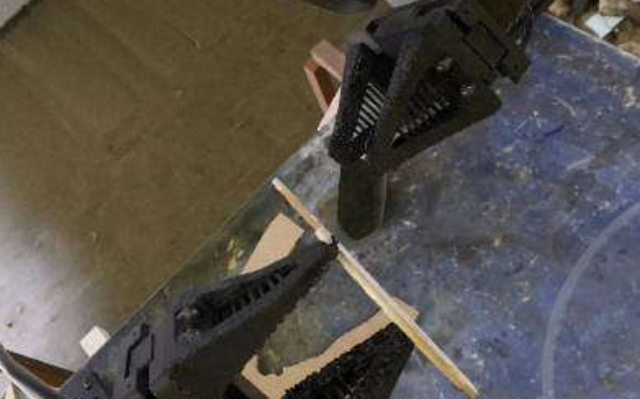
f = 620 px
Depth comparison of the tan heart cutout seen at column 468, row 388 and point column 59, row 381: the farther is point column 59, row 381.
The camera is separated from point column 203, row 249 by 62.8 centimeters.
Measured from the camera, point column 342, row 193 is 59.5 centimeters away.
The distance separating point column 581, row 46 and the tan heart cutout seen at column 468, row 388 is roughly 46.2 centimeters.
